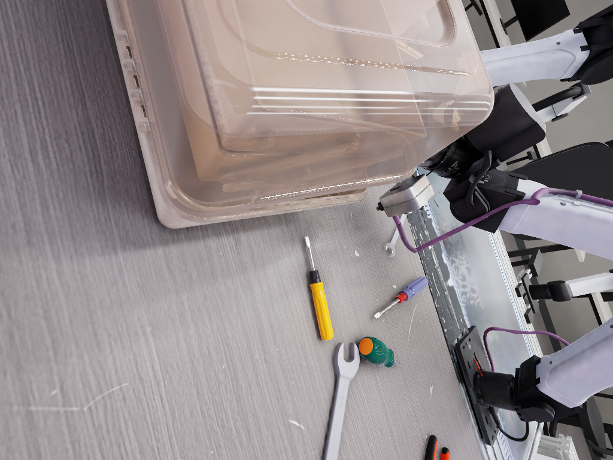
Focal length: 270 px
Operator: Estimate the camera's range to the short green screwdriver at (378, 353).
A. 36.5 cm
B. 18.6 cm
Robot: A
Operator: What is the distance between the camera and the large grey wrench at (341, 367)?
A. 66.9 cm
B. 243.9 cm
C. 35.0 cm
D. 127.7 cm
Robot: C
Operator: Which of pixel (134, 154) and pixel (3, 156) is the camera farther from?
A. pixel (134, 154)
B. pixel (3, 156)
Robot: A
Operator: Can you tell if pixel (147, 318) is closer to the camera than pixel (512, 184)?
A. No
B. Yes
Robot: B
